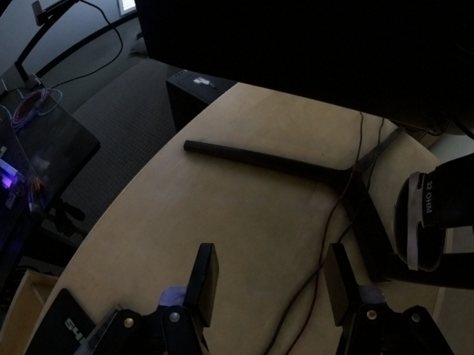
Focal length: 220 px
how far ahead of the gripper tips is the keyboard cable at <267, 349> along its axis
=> About 1.1 cm.
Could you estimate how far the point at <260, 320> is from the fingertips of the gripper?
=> 19.3 cm.
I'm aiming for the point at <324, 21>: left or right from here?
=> Pretty sure it's right.
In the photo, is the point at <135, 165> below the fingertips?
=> No.
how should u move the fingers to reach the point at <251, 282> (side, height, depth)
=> The point at <251, 282> is 2.1 cm to the left, 15.7 cm down and 9.0 cm forward.
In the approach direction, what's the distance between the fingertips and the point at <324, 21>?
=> Looks like 11.9 cm.
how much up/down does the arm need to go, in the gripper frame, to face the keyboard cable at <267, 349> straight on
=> I'd say 20.5 cm down.
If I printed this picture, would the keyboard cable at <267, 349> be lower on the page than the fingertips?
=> Yes.
